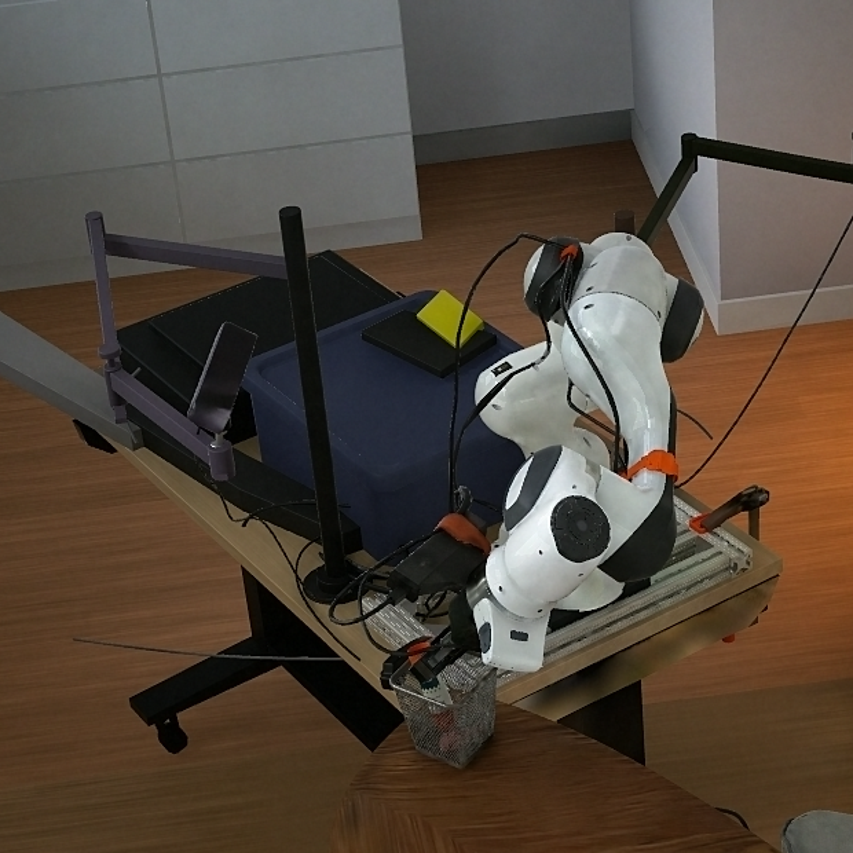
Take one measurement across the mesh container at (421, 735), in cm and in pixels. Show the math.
Real size ≈ 10.4 cm
Edges: (404, 717), (495, 706)
Apparent size = sqrt((495 - 404)^2 + (717 - 706)^2) = 92 px
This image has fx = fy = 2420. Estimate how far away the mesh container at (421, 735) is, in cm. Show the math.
Distance = focal length * real size / apparent size = 2420 * 10.4 / 92 = 273.6 cm
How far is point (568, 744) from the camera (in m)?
2.767
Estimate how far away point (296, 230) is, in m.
3.191
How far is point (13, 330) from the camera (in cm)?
417.7
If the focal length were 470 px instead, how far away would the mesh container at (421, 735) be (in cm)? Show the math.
Distance = focal length * real size / apparent size = 470 * 10.4 / 92 = 53.1 cm
